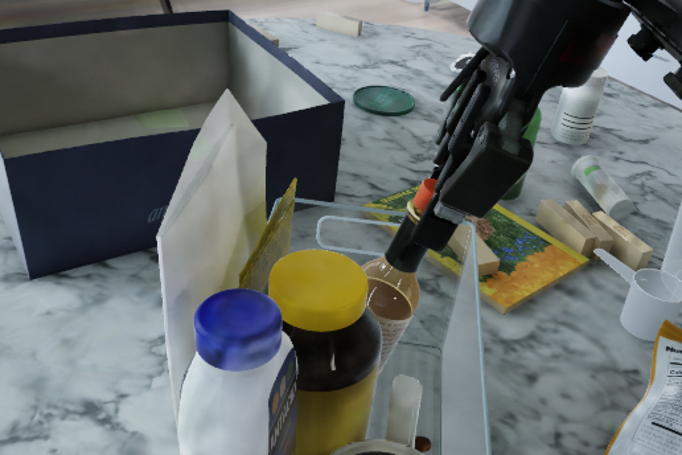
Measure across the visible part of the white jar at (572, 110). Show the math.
True size ≈ 4.8 cm
Edges: (558, 106), (594, 118)
Apparent size = √((594 - 558)² + (118 - 106)²) = 38 px
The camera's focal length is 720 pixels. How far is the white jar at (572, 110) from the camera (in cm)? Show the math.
Distance from the camera = focal length · true size / apparent size = 720 · 4.8 / 38 = 90.9 cm
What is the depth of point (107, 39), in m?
0.804
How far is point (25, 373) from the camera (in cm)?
52.7
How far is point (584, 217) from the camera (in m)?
0.740
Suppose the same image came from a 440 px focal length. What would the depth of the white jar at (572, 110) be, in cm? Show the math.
Distance from the camera = focal length · true size / apparent size = 440 · 4.8 / 38 = 55.6 cm
